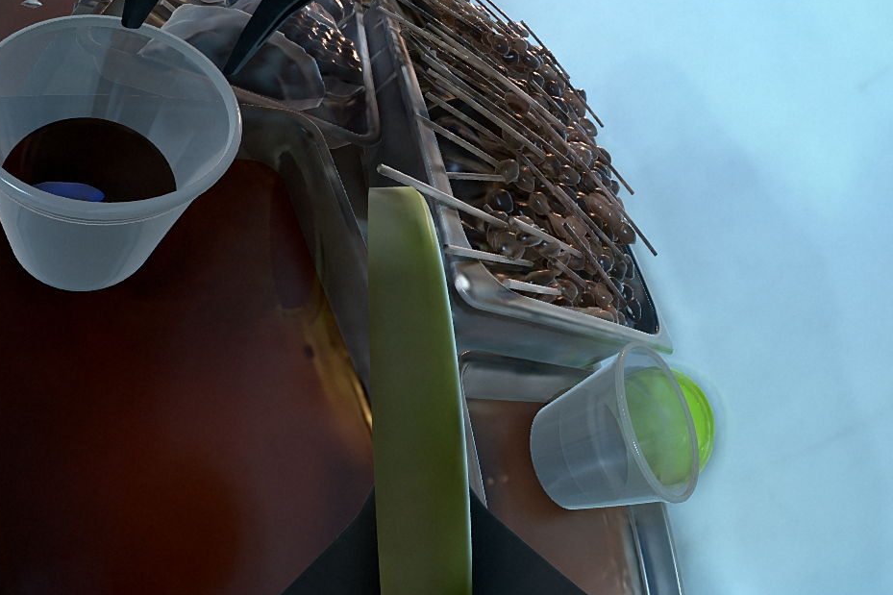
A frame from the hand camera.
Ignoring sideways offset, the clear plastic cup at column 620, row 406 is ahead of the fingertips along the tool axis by 5.9 inches.
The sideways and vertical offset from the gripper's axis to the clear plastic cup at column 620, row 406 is 5.7 inches to the right and 4.1 inches down.
